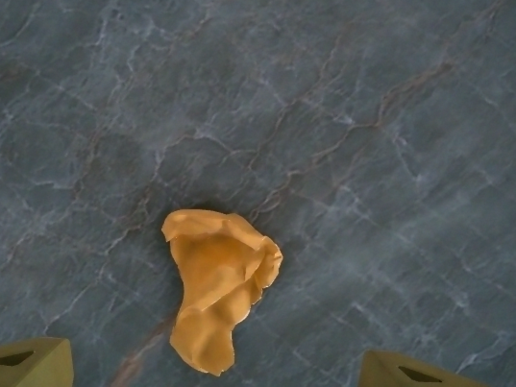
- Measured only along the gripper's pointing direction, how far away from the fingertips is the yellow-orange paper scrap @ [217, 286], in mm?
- Roughly 23mm.
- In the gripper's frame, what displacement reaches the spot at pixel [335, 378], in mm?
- 39mm right, 43mm down, 34mm forward.
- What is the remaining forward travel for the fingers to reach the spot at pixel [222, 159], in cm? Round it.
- Roughly 5cm.
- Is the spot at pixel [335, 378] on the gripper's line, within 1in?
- No.
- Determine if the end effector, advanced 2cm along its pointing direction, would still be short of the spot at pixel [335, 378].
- Yes.
